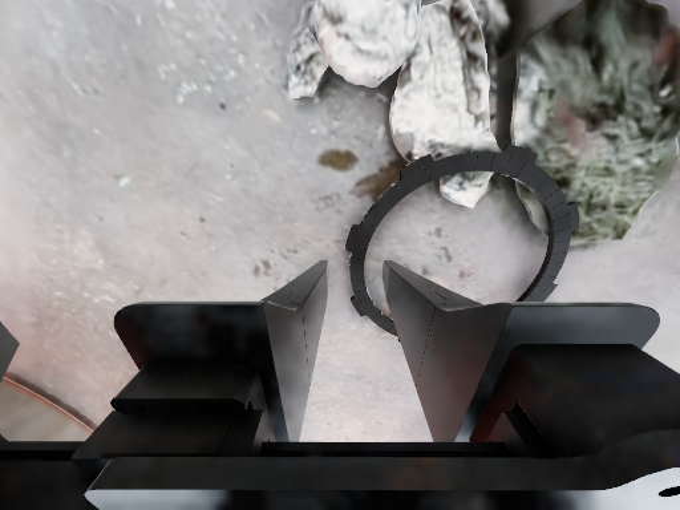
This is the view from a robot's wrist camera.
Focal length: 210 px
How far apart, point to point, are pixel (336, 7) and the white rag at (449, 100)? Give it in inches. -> about 2 inches
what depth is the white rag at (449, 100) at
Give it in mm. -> about 87 millimeters
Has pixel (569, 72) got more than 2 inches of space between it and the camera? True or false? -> true
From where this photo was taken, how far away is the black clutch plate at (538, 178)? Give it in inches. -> about 4 inches
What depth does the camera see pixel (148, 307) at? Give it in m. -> about 0.04 meters
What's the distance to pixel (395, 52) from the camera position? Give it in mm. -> about 78 millimeters
